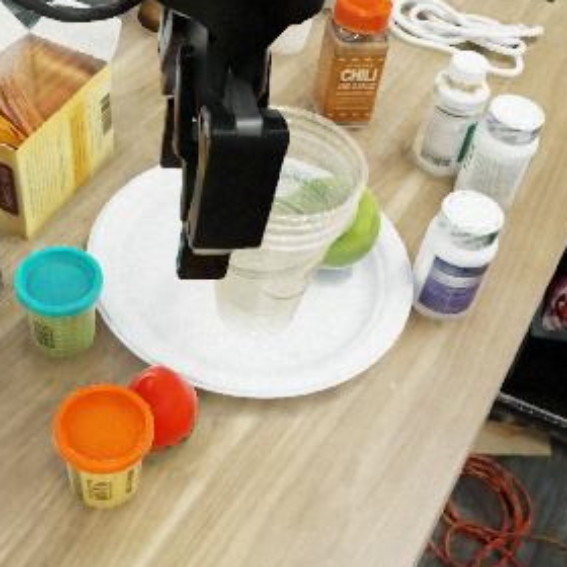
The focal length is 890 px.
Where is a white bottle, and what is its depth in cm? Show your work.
Position in the image: (484, 167)
Opposite edges: (466, 154), (524, 176)
Size in the image = √((524 - 466)² + (176 - 154)²) = 62 px
Physical size ≈ 4.6 cm
Depth = focal length · physical size / size in the image = 890 · 4.6 / 62 = 66.0 cm
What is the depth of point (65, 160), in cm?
61.3
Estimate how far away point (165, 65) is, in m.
0.374
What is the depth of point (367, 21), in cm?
65.9
